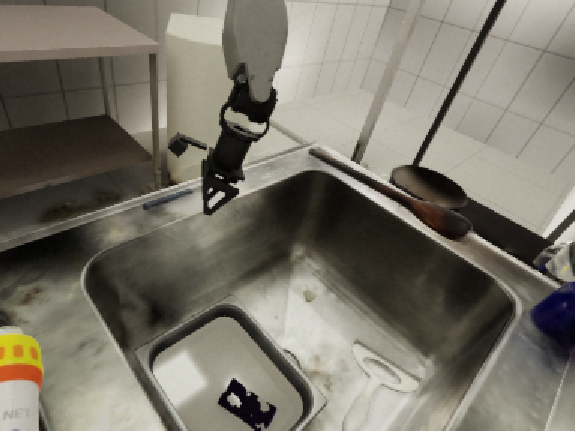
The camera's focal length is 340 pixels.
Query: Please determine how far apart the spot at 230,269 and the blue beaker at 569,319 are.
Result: 67.2 cm
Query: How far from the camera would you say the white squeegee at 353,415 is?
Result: 73.5 cm
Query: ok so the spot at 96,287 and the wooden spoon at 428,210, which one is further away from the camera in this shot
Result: the wooden spoon at 428,210
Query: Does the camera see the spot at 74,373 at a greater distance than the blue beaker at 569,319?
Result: no
